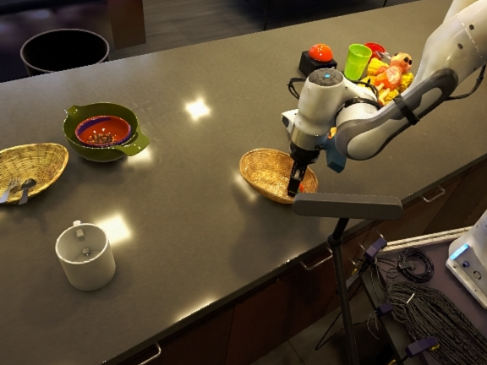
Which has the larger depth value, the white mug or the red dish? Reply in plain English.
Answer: Looking at the white mug and the red dish, the one further back is the red dish.
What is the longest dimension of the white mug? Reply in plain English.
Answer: Based on the photo, the length of the white mug is estimated at 14.6 cm.
